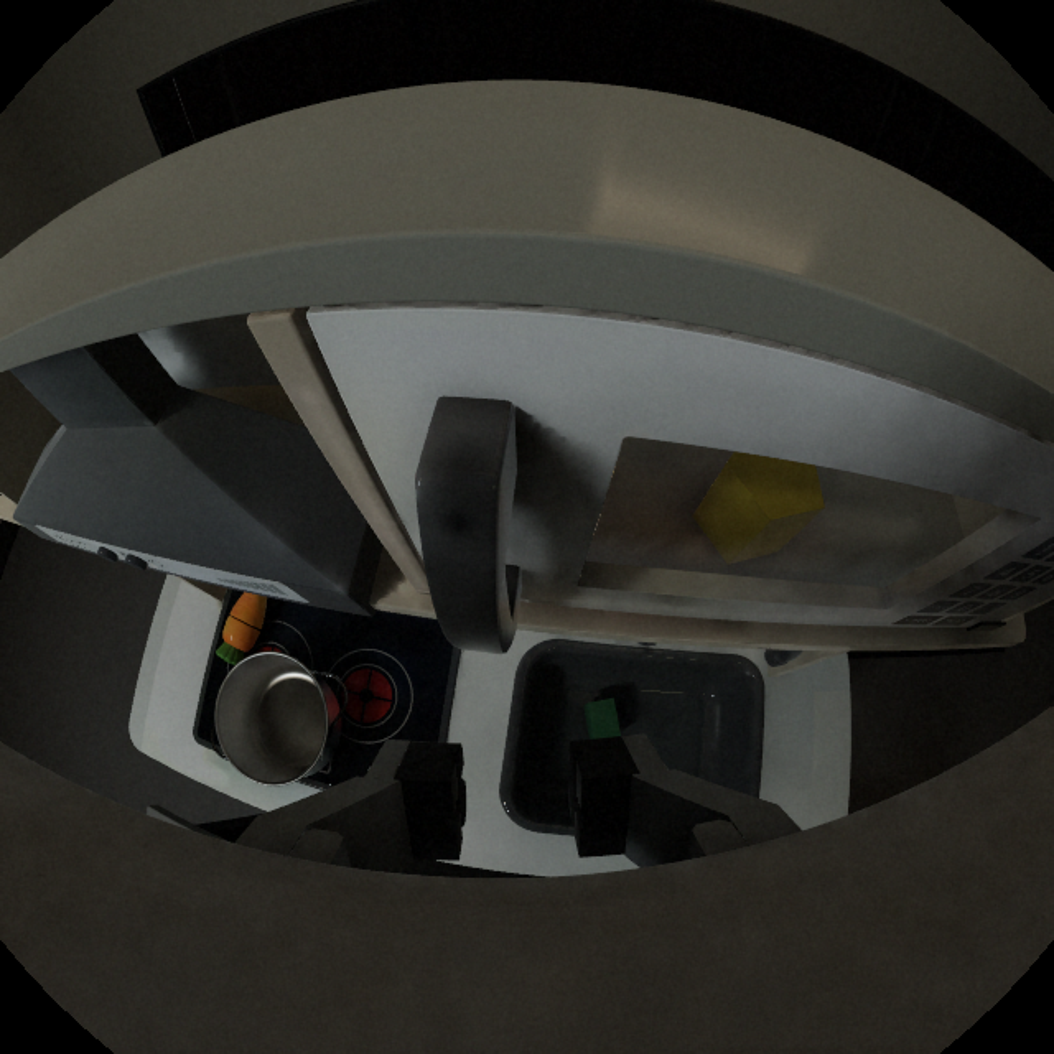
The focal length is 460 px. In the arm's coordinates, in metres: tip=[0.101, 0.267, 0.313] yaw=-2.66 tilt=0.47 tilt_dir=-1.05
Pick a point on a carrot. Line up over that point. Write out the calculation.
Carrot: at (254, 608)
Going straight down, the gripper lands at: (526, 743)
Error right in the image ≈ -0.266 m
Error up in the image ≈ 0.117 m
Image right, in the arm's axes = (cos(yaw), sin(yaw)) = (cos(-2.66), sin(-2.66)) = (-0.886, -0.463)
Image up, in the arm's axes = (-sin(yaw), cos(yaw)) = (0.463, -0.886)
Move = error right × image right + error up × image up = -0.266 × (-0.886, -0.463) + 0.117 × (0.463, -0.886) = (0.290, 0.019) m
Target = tip + move = (0.101, 0.267) + (0.290, 0.019) = (0.391, 0.286) m
Length of the move = √(0.290² + 0.019²) = 0.291 m
Lined up before the move (within 0.02 m)? 0.291 ≥ 0.02, so no
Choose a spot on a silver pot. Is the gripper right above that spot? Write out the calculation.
Silver pot: at (295, 736)
Going straight down, the gripper lands at: (526, 743)
Error right in the image ≈ -0.221 m
Error up in the image ≈ -0.003 m
Image right, in the arm's axes = (cos(yaw), sin(yaw)) = (cos(-2.66), sin(-2.66)) = (-0.886, -0.463)
Image up, in the arm's axes = (-sin(yaw), cos(yaw)) = (0.463, -0.886)
Move = error right × image right + error up × image up = -0.221 × (-0.886, -0.463) + (-0.003) × (0.463, -0.886) = (0.194, 0.105) m
Target = tip + move = (0.101, 0.267) + (0.194, 0.105) = (0.295, 0.372) m
Length of the move = √(0.194² + 0.105²) = 0.221 m
Lined up (within 0.02 m)? 0.221 ≥ 0.02, so no
